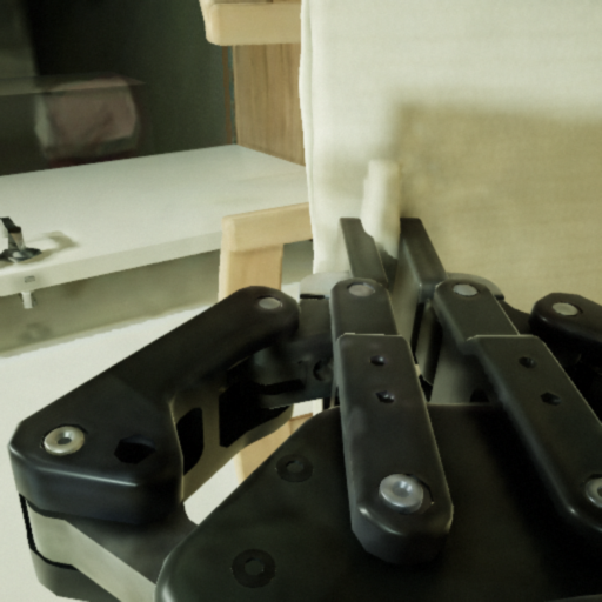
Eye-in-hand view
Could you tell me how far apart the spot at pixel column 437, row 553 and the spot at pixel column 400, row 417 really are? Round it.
2 cm
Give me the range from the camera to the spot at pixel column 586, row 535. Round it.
8 cm
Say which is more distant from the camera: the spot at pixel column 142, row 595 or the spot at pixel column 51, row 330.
The spot at pixel column 51, row 330
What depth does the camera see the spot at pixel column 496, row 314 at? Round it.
12 cm
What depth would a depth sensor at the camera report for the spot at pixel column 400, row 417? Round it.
9 cm
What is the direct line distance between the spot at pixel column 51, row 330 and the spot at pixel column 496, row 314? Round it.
151 cm
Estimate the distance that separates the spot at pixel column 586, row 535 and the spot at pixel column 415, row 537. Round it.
2 cm
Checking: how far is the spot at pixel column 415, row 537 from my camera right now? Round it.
7 cm
